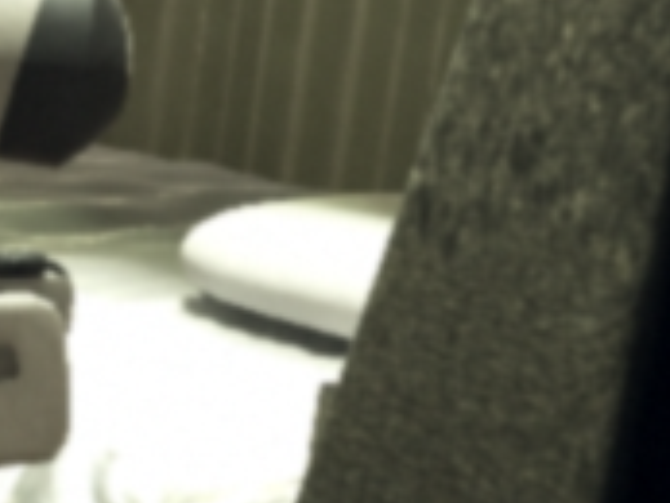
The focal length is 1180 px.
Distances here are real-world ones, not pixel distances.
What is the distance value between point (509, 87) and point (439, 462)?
253 millimetres

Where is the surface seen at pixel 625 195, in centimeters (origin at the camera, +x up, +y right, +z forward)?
(3.4, 16.7, 75.4)

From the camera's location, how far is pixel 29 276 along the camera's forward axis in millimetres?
490

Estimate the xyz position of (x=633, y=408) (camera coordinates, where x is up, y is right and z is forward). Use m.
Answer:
(-0.099, 0.182, 0.802)

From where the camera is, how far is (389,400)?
2.752ft

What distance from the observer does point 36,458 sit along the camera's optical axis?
0.491 meters

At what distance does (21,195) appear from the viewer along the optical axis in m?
2.160

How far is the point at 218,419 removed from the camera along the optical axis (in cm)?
114.3

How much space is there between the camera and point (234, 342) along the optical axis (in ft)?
4.557

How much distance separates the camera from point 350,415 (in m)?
0.854

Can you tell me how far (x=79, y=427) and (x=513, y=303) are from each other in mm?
476

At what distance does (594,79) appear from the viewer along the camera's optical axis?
2.481ft

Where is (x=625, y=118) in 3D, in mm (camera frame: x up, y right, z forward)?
(79, 167, 750)

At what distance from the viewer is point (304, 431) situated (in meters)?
1.173

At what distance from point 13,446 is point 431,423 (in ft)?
1.303
